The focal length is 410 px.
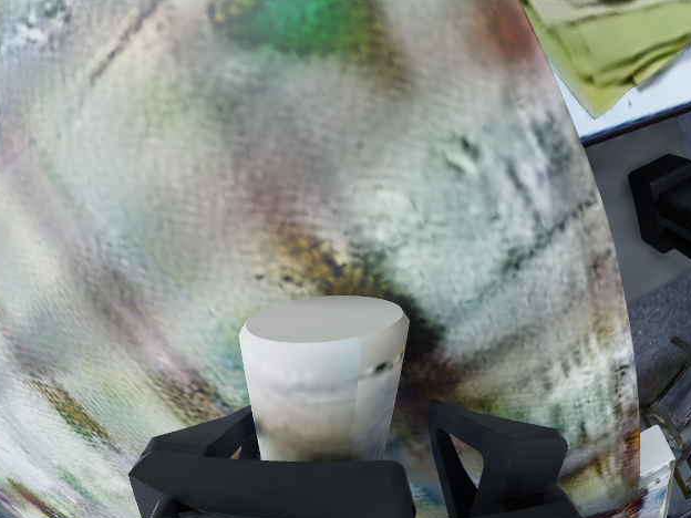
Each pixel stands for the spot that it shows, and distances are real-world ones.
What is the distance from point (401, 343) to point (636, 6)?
1.387ft

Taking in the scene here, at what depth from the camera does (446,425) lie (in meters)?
0.147

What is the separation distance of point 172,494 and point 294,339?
54 mm

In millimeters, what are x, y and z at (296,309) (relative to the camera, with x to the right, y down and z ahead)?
(-17, 18, 141)

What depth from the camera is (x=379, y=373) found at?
12.0 centimetres

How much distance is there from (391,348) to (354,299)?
0.112 feet

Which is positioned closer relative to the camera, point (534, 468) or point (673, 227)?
point (534, 468)

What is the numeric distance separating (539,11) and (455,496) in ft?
1.313

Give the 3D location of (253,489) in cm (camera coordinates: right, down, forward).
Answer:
(-2.1, 5.4, 8.3)

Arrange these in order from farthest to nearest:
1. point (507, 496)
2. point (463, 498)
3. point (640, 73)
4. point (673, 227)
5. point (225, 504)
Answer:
point (673, 227), point (640, 73), point (463, 498), point (507, 496), point (225, 504)

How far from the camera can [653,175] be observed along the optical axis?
597 mm

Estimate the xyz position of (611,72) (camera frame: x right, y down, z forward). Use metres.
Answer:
(0.270, -0.191, 0.320)

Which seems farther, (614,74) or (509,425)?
(614,74)

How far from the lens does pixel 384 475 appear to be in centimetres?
8.6

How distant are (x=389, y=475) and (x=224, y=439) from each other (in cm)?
5.1

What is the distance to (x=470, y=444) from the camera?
12.4 centimetres

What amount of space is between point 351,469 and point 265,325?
0.179ft

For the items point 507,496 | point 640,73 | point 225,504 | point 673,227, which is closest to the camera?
point 225,504

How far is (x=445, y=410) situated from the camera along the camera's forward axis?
14.9cm

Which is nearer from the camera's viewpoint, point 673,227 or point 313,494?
point 313,494

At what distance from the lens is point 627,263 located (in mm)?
731

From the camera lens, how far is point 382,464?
3.56 inches

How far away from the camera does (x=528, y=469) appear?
0.322 ft
